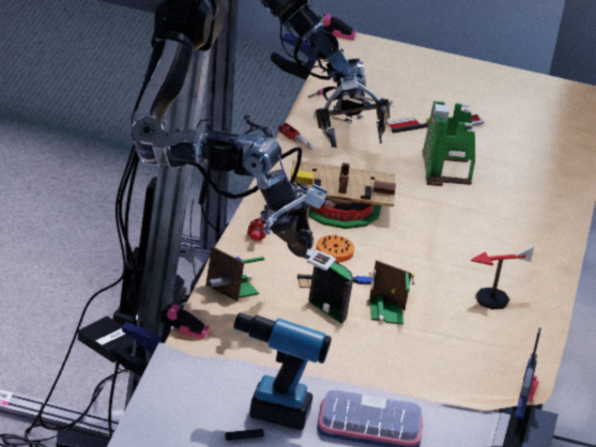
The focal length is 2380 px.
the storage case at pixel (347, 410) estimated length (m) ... 0.19
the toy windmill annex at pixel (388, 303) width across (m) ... 0.08
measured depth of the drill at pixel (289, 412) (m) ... 4.28
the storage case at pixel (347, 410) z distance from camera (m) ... 4.30
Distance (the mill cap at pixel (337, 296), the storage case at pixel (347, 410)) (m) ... 0.38
